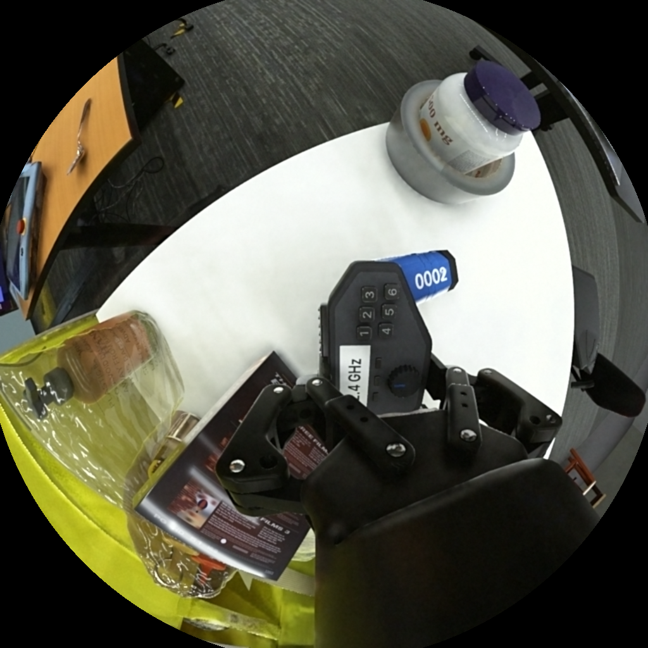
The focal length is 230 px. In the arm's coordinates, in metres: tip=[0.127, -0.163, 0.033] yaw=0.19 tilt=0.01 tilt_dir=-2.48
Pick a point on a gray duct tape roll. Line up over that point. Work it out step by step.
Gray duct tape roll: at (414, 163)
Going straight down, the gripper lands at: (363, 336)
Gap right in the image: about 0.033 m
Gap up in the image: about 0.141 m
Image right, in the arm's axes = (cos(yaw), sin(yaw)) = (cos(0.19), sin(0.19)) = (0.982, 0.189)
Image up, in the arm's axes = (-sin(yaw), cos(yaw)) = (-0.189, 0.982)
Move = gap right * image right + gap up * image up = 0.033 * (0.982, 0.189) + 0.141 * (-0.189, 0.982) = (0.006, 0.145) m
New position = tip + move = (0.127, -0.163) + (0.006, 0.145) = (0.133, -0.018) m
Length of the move = sqrt(0.006^2 + 0.145^2) = 0.145 m
Lined up before the move (within 0.02 m)? 0.145 >= 0.02, so no
